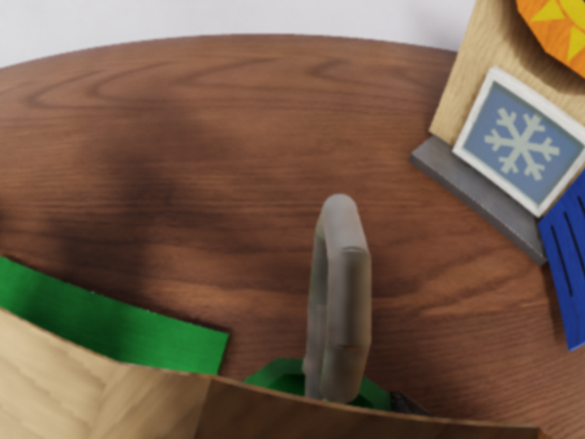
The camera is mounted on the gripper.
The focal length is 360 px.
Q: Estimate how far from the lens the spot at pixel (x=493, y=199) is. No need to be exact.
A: 0.26 m
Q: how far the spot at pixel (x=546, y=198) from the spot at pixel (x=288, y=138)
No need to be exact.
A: 0.22 m
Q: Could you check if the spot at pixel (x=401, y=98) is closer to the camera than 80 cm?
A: yes
